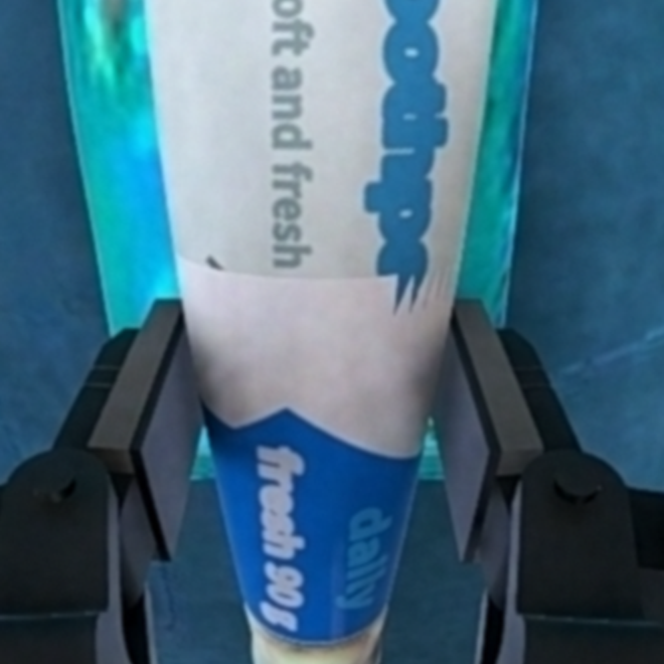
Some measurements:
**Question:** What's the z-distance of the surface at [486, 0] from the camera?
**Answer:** 6.7 centimeters

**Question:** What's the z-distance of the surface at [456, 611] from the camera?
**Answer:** 26.9 centimeters

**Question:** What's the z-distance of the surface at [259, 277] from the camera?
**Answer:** 7.8 centimeters

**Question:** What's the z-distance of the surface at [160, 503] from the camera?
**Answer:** 7.6 centimeters

